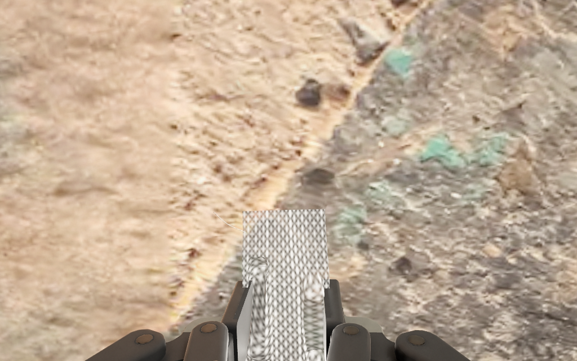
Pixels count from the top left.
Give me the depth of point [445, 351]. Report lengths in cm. 10.1 centimetres
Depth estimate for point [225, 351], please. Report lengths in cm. 10.6 centimetres
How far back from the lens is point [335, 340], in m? 0.109 metres
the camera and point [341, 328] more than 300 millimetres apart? no
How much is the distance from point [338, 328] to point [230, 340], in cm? 3.6 centimetres
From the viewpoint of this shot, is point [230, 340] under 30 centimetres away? yes
